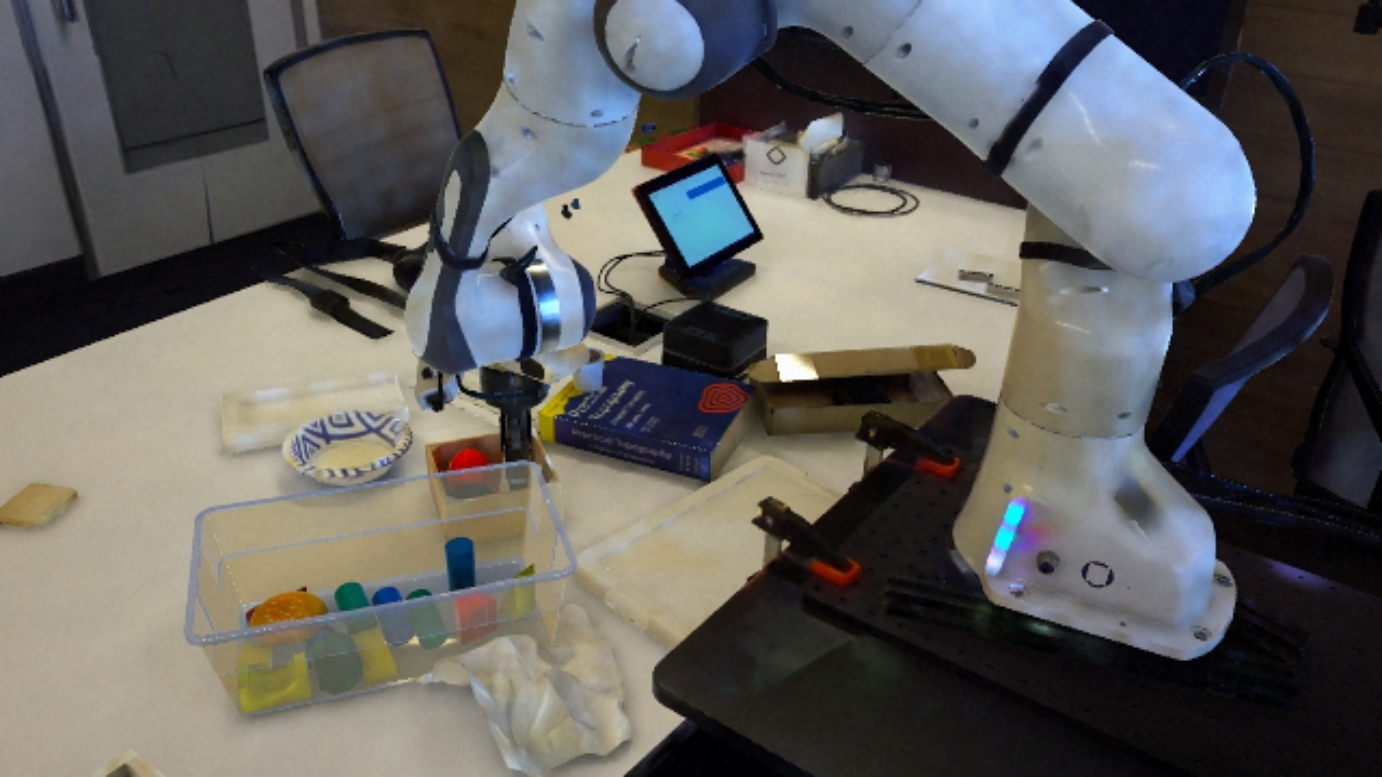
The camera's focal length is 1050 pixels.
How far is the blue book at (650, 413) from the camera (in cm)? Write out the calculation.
Real size ≈ 25.5 cm
Edges: (559, 390), (744, 437)
Apparent size = √((744 - 559)² + (437 - 390)²) = 191 px
Depth = focal length · real size / apparent size = 1050 · 25.5 / 191 = 140.2 cm
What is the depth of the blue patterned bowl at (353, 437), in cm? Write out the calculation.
Real size ≈ 14.9 cm
Edges: (283, 447), (409, 447)
Apparent size = 409 - 283 = 126 px
Depth = focal length · real size / apparent size = 1050 · 14.9 / 126 = 124.2 cm
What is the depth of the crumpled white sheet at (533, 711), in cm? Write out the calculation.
Real size ≈ 12.5 cm
Edges: (502, 636), (556, 766)
Apparent size = √((556 - 502)² + (766 - 636)²) = 141 px
Depth = focal length · real size / apparent size = 1050 · 12.5 / 141 = 93.1 cm
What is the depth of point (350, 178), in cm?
222.6
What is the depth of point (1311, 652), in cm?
83.7
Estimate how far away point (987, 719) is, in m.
0.774
